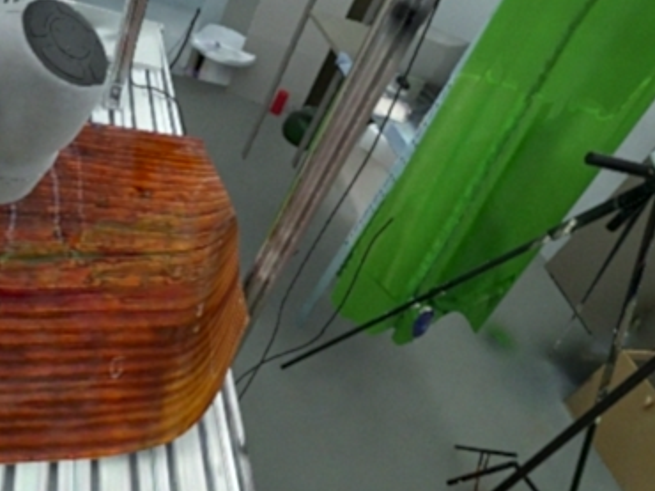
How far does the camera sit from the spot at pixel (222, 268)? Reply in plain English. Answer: The depth is 0.80 m.
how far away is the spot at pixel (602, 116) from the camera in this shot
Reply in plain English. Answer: Maybe 1.47 m.
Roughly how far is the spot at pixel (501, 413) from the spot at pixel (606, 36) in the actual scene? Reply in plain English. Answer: I'd say 1.23 m.
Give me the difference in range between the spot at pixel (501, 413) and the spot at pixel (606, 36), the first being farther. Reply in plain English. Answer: The spot at pixel (501, 413) is 0.74 m farther back.
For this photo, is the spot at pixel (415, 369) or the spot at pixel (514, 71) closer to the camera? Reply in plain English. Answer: It's the spot at pixel (514, 71).
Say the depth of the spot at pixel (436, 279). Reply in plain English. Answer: 1.60 m, roughly.
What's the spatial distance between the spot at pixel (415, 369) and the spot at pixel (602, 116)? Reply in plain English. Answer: I'd say 0.97 m.
